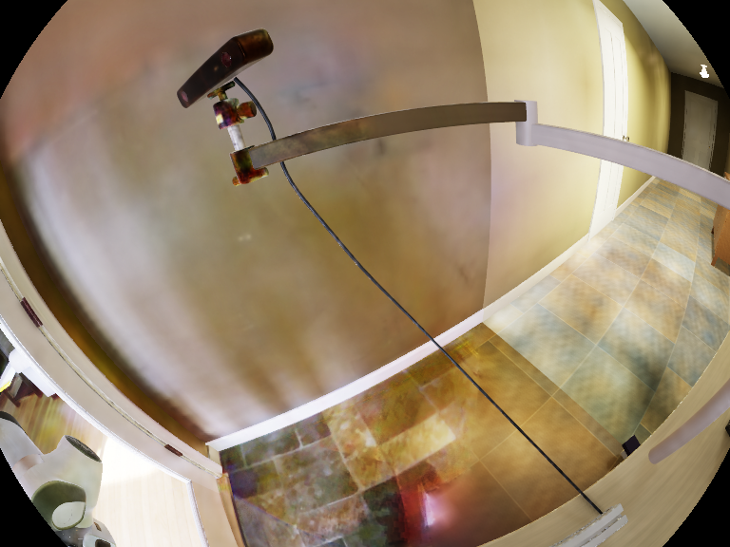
In camera coordinates, the spot at (453, 128) has a depth of 86.2 cm.
The 3D distance between the spot at (326, 384) and the spot at (193, 173) comes to 99.3 cm.
When the spot at (509, 331) and the spot at (276, 527) are compared by camera distance, the farther is the spot at (509, 331).
